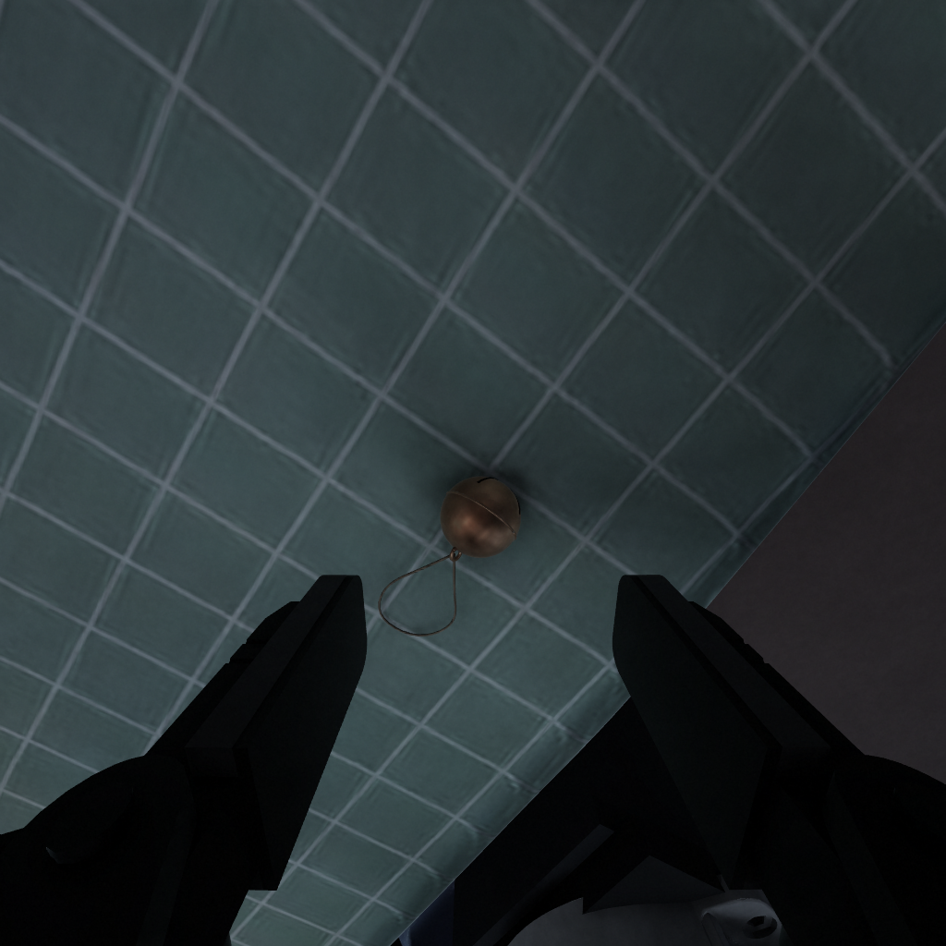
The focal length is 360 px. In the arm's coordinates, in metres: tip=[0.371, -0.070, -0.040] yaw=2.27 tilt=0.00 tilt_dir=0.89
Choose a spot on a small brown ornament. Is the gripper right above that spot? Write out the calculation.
Small brown ornament: at (475, 510)
Going straight down, the gripper lands at: (484, 539)
Error right in the picture: about -0.003 m
Error up in the picture: about 0.009 m
Picture right, in the arm's axes = (cos(yaw), sin(yaw)) = (cos(2.27), sin(2.27)) = (-0.644, 0.765)
Picture up, in the arm's axes = (-sin(yaw), cos(yaw)) = (-0.765, -0.644)
Move = error right * picture right + error up * picture up = -0.003 * (-0.644, 0.765) + 0.009 * (-0.765, -0.644) = (-0.005, -0.008) m
New position = tip + move = (0.371, -0.070) + (-0.005, -0.008) = (0.366, -0.078) m
Distance to move = sqrt((-0.005)^2 + (-0.008)^2) = 0.009 m
Lined up (within 0.02 m)? 0.009 < 0.02, so yes
